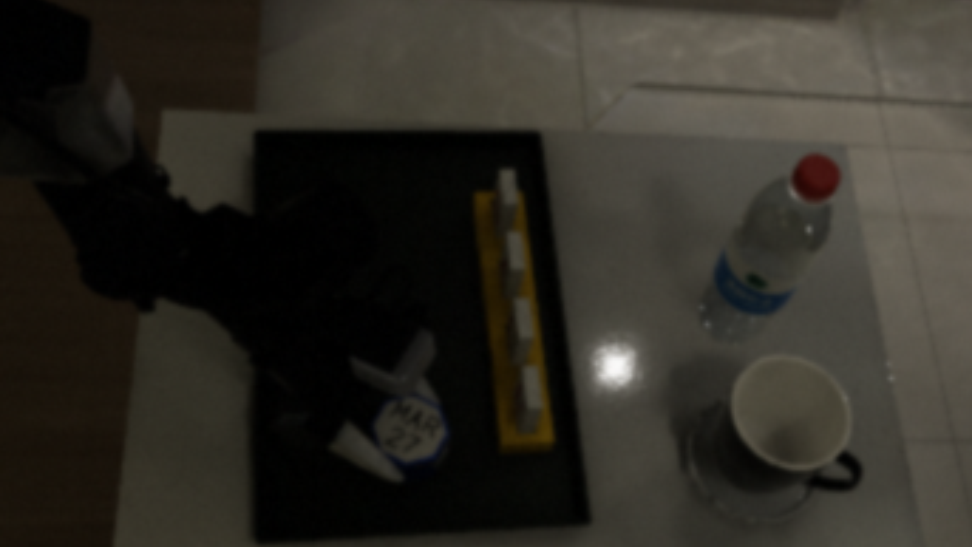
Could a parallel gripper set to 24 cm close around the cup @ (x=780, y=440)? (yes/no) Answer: Yes
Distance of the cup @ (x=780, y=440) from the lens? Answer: 90.4 cm
